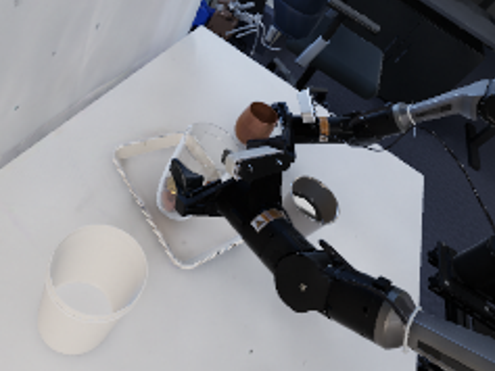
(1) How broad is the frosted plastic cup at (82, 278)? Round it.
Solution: about 4 inches
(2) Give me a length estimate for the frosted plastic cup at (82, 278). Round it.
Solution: about 6 inches
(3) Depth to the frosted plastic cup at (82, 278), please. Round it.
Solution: about 21 inches
